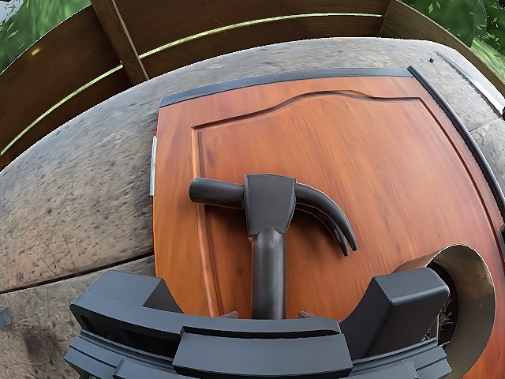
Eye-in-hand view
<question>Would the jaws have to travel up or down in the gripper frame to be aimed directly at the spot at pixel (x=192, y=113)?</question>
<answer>Up.</answer>
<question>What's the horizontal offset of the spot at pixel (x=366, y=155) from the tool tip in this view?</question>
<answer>Right 10.2cm.</answer>
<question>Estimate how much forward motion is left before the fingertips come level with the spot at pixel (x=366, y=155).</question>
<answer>11.2cm.</answer>
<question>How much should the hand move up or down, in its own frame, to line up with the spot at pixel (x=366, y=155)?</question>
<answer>Up 9.9cm.</answer>
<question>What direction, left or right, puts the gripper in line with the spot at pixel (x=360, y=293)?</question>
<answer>Right.</answer>
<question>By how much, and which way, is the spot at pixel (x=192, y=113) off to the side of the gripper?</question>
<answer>Left 9.5cm.</answer>
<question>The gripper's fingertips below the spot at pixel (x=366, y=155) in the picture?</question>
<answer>Yes.</answer>
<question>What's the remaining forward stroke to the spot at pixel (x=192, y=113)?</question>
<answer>16.0cm.</answer>
